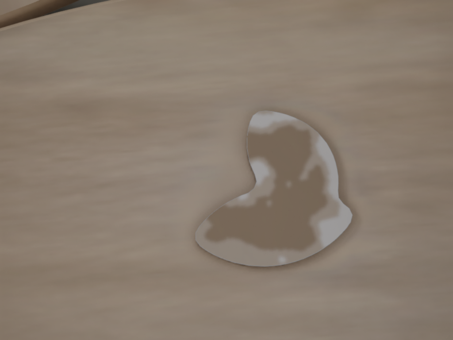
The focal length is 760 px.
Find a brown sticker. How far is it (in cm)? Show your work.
Location: (257, 232)
Opposite edges: (254, 266), (318, 133)
Apparent size = √((318 − 254)² + (266 − 133)²) = 148 px
Physical size ≈ 6.1 cm
Distance = focal length × physical size ÷ apparent size = 760 × 6.1 ÷ 148 = 31.3 cm
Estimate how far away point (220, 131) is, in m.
0.318
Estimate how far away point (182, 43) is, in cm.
33.5
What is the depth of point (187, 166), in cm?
31.3
